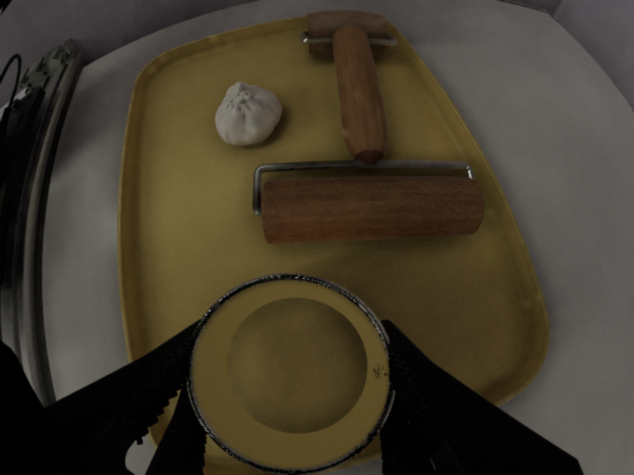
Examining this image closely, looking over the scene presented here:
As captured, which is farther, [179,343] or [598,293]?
[598,293]

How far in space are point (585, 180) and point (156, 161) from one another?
328mm

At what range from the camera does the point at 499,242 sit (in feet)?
0.47

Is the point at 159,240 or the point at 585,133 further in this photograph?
the point at 585,133

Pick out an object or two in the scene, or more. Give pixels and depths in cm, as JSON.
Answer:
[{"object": "white dough bun", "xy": [252, 124], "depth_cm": 14.4}, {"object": "round ring cutter", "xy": [243, 438], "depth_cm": 7.4}, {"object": "wooden double-ended rolling pin", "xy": [419, 217], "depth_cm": 12.2}]

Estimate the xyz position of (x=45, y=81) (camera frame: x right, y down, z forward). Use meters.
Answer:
(-0.325, -0.187, 0.200)

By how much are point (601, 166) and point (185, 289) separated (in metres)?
0.35

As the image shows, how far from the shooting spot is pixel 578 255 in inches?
5.69

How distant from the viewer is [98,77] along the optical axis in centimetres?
20.5

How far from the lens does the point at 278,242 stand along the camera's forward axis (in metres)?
0.13

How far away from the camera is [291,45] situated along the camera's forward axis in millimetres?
198

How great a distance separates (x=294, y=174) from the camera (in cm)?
15.8

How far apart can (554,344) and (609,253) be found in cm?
10.1

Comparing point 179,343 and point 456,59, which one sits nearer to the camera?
point 179,343

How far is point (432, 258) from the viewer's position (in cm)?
14.3

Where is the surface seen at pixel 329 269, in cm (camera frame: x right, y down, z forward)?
(0.6, 1.6, 14.1)

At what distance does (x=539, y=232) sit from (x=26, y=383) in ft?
0.70

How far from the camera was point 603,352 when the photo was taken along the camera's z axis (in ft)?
0.40
